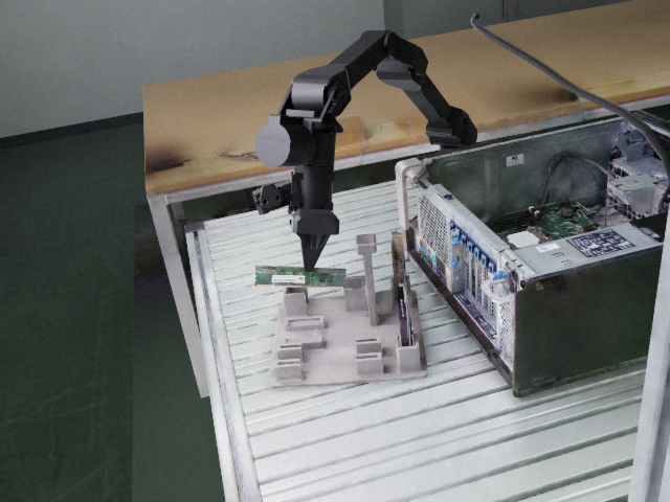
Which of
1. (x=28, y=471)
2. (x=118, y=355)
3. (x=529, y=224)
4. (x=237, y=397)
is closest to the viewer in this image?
(x=237, y=397)

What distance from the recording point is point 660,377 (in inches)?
14.87

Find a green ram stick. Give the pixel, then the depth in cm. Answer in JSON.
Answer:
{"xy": [307, 278], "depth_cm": 98.5}

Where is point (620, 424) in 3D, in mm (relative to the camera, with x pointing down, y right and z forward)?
(203, 334, 782)

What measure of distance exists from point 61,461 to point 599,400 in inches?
67.37

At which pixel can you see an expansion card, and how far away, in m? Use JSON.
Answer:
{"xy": [399, 265], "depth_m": 0.992}

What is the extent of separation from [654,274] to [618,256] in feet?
0.200

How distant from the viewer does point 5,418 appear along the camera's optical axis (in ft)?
7.256

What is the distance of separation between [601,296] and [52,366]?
2155 millimetres

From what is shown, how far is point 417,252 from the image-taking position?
45.05 inches

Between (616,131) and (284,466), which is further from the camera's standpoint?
(616,131)

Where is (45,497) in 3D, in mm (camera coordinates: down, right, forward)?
(698, -819, 1892)

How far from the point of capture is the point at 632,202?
3.543 feet

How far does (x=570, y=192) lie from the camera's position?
1.217 m

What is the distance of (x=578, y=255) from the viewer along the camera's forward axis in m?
0.796

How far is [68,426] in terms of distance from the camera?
2.144 meters

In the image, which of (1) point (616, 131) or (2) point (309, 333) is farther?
(1) point (616, 131)

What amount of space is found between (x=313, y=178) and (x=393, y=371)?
28.6 centimetres

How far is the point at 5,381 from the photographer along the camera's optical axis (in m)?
2.393
